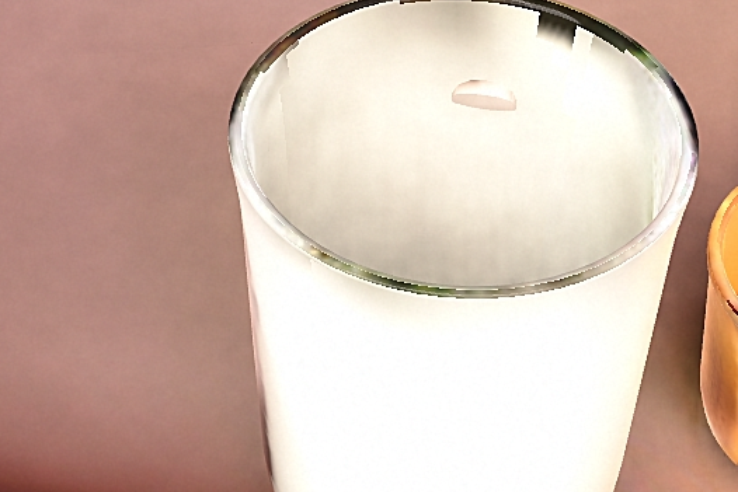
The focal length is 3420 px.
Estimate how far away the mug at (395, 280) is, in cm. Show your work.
True span ≈ 7.9 cm
Endpoints: (244, 241), (649, 346)
Apparent span = sqrt((649 - 244)^2 + (346 - 241)^2) = 418 px
Distance from the camera = focal length * true span / apparent span = 3420 * 7.9 / 418 = 64.6 cm
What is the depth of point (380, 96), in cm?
67.5
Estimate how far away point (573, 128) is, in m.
0.671
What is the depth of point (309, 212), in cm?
68.1
